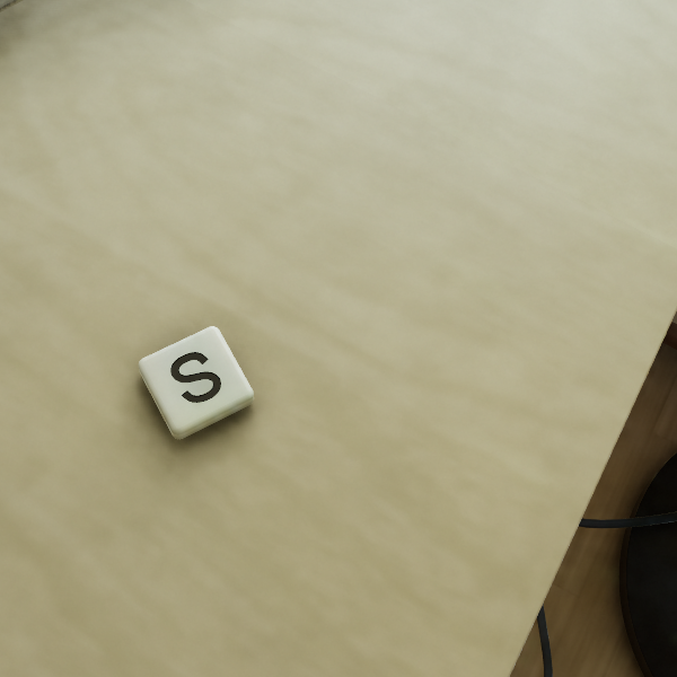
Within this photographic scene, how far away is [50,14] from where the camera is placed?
0.251m

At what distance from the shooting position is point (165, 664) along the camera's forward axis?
0.195 meters

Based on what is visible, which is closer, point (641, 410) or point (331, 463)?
point (331, 463)

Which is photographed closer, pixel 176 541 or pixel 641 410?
pixel 176 541

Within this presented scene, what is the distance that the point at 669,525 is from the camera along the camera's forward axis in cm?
94.8

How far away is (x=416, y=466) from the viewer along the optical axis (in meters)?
0.213

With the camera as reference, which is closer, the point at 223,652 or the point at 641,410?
the point at 223,652

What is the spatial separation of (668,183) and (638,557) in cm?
76.9

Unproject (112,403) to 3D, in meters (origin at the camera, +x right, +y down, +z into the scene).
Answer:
(-0.048, 0.014, 0.214)

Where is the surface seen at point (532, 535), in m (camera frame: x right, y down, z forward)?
(0.041, 0.041, 0.209)

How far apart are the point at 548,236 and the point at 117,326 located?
0.332 feet

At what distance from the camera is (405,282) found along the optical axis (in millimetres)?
229

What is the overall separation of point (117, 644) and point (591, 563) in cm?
84.3

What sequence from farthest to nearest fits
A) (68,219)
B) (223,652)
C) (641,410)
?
(641,410) > (68,219) > (223,652)

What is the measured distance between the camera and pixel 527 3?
0.861 ft

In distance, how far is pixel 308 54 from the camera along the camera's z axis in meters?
0.251

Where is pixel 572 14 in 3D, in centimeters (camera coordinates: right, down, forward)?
(6.1, -8.5, 26.2)

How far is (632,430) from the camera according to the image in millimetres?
1024

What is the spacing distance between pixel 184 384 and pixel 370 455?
1.65 inches

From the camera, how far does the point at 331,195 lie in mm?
237

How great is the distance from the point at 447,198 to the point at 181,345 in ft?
0.239

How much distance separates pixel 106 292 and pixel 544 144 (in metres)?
0.111

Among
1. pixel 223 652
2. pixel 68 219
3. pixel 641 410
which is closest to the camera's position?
pixel 223 652
